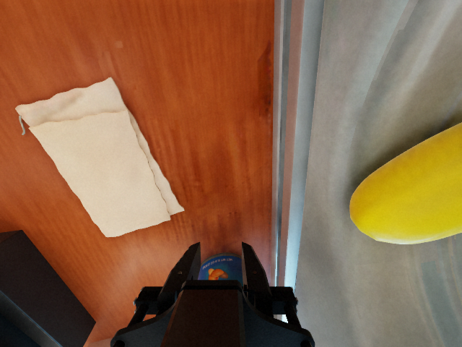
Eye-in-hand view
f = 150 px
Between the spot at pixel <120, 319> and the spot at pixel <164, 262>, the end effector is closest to the spot at pixel <164, 262>.
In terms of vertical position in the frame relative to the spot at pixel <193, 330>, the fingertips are further up.
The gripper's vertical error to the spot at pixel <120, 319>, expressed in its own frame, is 12.9 centimetres down.
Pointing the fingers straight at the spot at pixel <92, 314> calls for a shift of 16.8 centimetres to the left and 11.1 centimetres down.
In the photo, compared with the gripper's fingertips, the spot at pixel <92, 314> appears lower.
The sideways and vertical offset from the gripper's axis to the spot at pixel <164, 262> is 6.8 centimetres to the left and 3.3 centimetres down.
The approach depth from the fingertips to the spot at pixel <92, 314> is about 3.0 centimetres.
